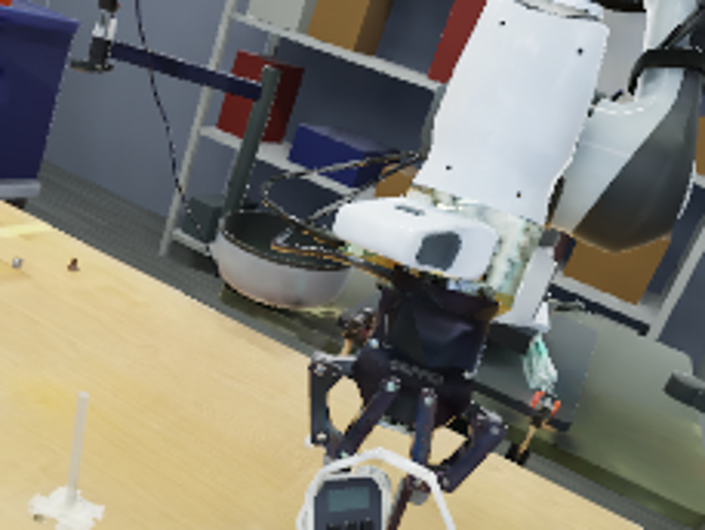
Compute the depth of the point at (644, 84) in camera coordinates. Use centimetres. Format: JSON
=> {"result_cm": 59.0}
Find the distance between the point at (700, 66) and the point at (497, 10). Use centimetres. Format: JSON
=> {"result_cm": 16.2}
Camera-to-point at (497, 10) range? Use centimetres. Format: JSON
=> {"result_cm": 49.5}
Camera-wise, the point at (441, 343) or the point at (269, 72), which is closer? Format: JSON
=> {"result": "point at (441, 343)"}
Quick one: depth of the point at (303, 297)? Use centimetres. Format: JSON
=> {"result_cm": 94.3}
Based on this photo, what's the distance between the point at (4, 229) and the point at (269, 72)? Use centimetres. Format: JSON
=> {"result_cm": 43.8}
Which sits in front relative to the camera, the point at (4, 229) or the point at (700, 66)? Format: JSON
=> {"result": "point at (700, 66)"}
